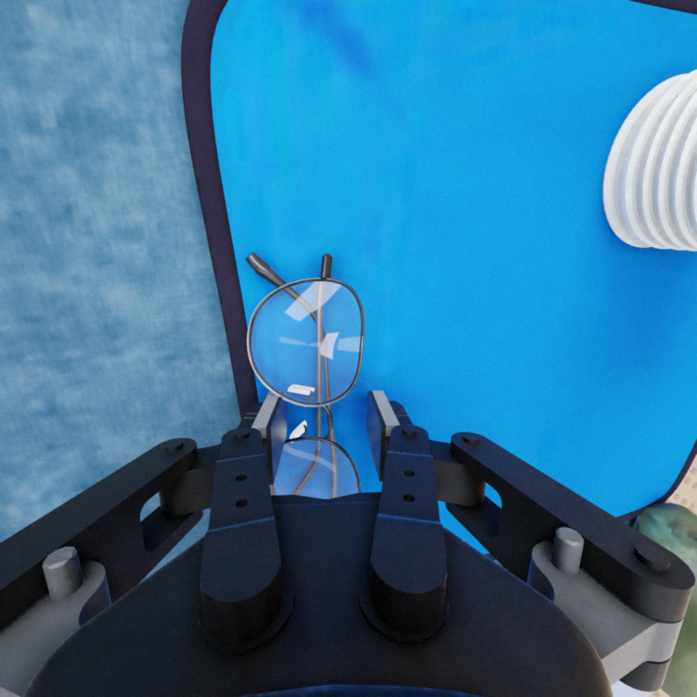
1. Please report the distance between the lens and the point at (286,261). In inches, please.
5.4 inches
2. I'm trying to figure out if the point at (626,406) or the point at (455,499) is closer to the camera. Which?
the point at (455,499)
3. Of the point at (508,501) and the point at (66,366), which has the smaller depth?
the point at (508,501)
4. Give me the range from the camera to the eyeglasses seen at (329,337). In inches, please.
5.2 inches
5. Could you check if the point at (642,142) is closer to the camera than 10 inches?
yep
6. Is the point at (273,261) less than 9 inches away from where the picture was taken?
yep
7. Give the 3D distance separating the point at (286,261) and the point at (273,261). In inches, please.
0.2 inches
